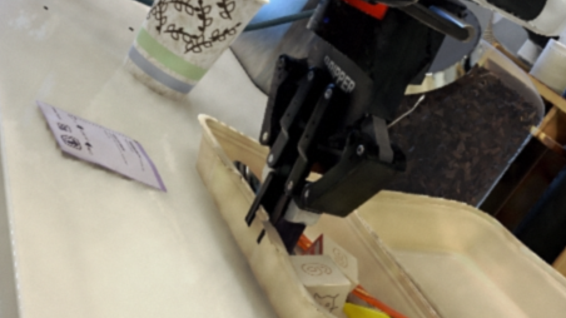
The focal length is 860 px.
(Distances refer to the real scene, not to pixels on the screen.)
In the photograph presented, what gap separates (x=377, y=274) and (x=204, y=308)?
196 mm

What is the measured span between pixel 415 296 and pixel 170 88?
0.914 feet

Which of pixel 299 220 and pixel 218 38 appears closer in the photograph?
pixel 299 220

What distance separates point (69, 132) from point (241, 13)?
0.767 ft

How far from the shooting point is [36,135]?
0.486 metres

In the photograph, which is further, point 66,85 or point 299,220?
point 66,85

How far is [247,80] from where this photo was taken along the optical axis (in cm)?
100.3

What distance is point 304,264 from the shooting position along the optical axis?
0.475 m

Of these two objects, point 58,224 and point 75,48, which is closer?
point 58,224

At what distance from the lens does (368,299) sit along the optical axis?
0.541m

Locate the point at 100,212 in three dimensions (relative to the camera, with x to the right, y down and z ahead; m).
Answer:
(-0.095, 0.028, 0.451)

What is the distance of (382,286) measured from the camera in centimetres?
58.5

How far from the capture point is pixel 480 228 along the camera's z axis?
756 mm

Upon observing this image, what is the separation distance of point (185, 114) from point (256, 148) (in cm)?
9.9

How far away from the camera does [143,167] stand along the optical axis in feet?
1.758

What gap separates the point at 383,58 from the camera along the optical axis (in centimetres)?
44.5

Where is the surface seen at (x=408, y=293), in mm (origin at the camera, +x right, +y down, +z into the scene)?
(84, 90, 570)
